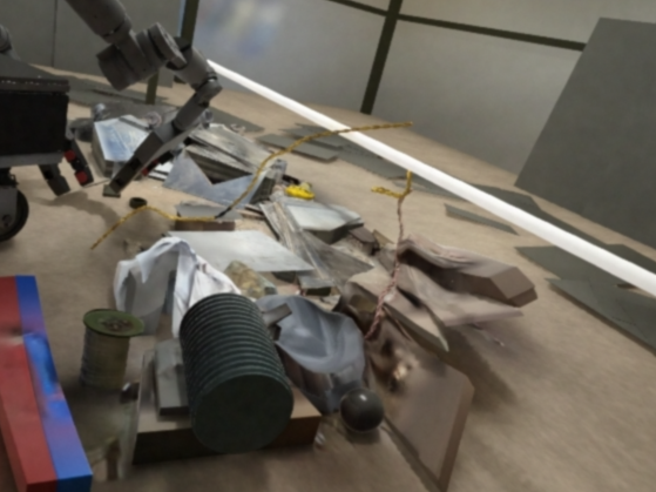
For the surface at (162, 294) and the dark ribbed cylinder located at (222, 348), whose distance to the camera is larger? the surface at (162, 294)
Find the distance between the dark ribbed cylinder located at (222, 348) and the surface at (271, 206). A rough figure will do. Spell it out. forty-five inches
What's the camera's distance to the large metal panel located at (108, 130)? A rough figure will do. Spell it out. seventy-nine inches
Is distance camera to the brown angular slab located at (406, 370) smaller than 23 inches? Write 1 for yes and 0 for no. 0
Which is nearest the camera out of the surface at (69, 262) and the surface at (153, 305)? the surface at (153, 305)
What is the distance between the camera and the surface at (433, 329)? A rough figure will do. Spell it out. forty-one inches
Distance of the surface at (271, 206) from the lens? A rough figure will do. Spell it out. seventy-four inches
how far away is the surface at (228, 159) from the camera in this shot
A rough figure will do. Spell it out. eighty inches
